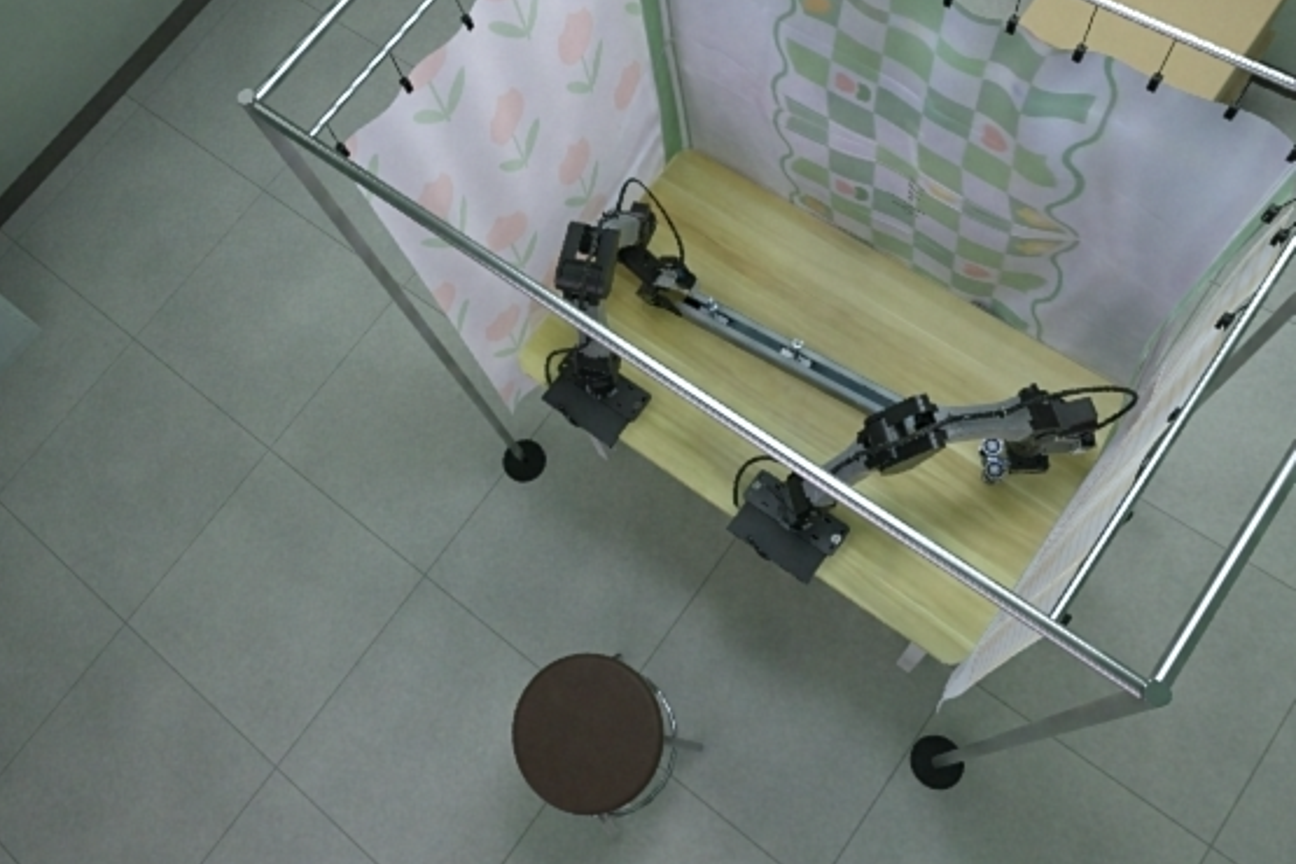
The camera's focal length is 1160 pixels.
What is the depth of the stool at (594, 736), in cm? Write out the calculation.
Actual span ≈ 32.5 cm
Edges: (537, 794), (651, 681)
Span in the image = √((651 - 537)² + (794 - 681)²) = 161 px
Depth = focal length · actual span / span in the image = 1160 · 32.5 / 161 = 234.2 cm
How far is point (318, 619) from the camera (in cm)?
307.3
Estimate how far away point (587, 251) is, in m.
2.076
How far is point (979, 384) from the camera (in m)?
2.235
